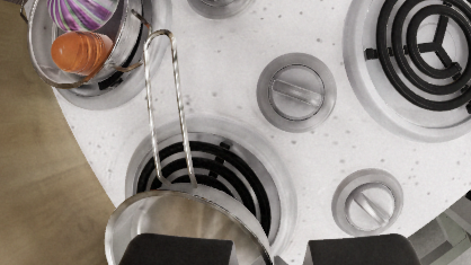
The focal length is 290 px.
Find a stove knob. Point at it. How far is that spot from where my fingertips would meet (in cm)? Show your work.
Where the fingertips would meet: pixel (268, 261), depth: about 14.6 cm
Stove knob: pixel (295, 90), depth: about 17.2 cm
Forward = object depth - fingertip depth = 17.2 - 14.6 = 2.6 cm
Right of the fingertips: about 1.6 cm
Down from the fingertips: about -9.5 cm
Total distance = sqrt(forward^2 + right^2 + down^2) = sqrt(2.6^2 + 1.6^2 + (-9.5)^2) = 10.0 cm
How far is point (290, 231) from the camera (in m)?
0.191
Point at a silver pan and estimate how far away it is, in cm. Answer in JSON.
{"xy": [228, 214], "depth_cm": 12.4}
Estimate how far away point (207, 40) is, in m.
0.198
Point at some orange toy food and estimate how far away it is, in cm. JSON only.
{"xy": [67, 49], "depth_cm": 12.9}
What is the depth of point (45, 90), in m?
0.203
